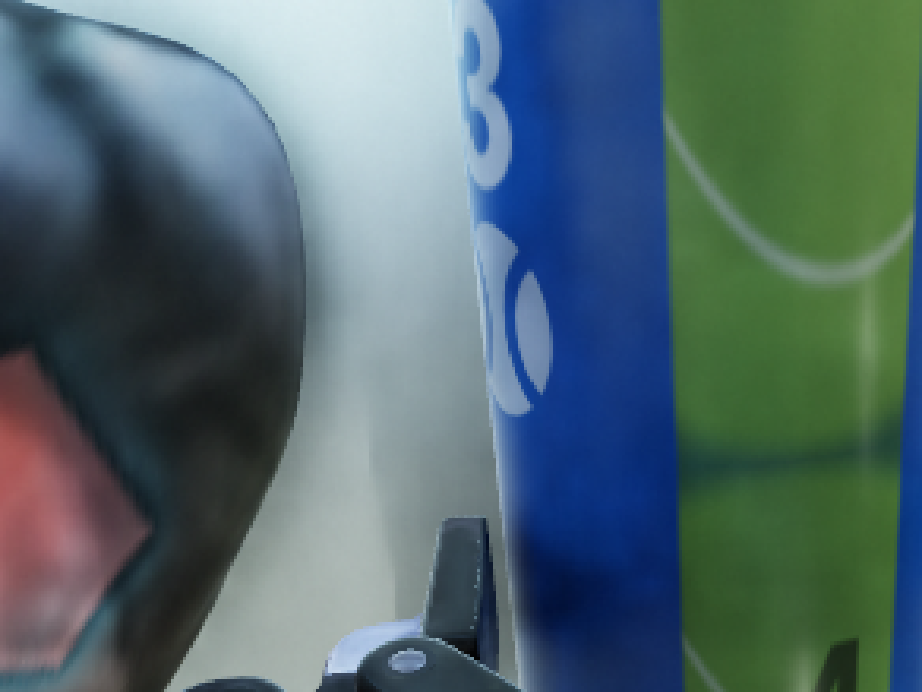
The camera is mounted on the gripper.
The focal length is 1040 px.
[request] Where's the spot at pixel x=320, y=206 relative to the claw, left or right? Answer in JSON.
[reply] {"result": "left"}
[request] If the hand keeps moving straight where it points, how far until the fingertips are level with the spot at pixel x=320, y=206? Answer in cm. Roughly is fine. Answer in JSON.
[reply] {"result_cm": 3}
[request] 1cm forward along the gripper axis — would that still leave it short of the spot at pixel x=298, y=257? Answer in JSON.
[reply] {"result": true}
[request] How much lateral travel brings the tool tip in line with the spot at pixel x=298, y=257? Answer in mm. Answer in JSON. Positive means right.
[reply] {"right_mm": -77}
